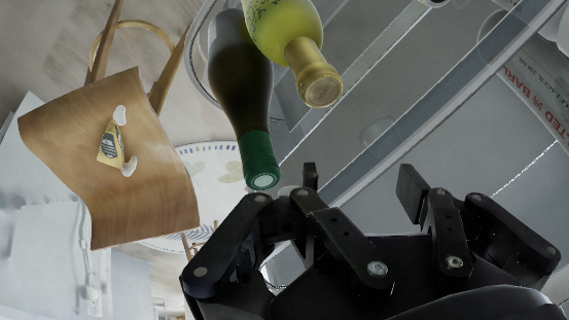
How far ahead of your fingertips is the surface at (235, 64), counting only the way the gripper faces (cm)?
That'd be 11.5 cm.
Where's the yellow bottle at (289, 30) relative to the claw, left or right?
Left.
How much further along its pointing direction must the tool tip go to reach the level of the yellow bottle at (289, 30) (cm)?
7.0 cm in the pointing direction.
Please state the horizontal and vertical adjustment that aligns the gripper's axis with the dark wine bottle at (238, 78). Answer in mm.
It's 93 mm to the left and 52 mm up in the gripper's frame.
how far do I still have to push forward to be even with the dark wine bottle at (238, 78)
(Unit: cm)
10.3 cm in the pointing direction.
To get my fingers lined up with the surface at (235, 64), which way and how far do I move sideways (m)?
It's 0.098 m to the left.
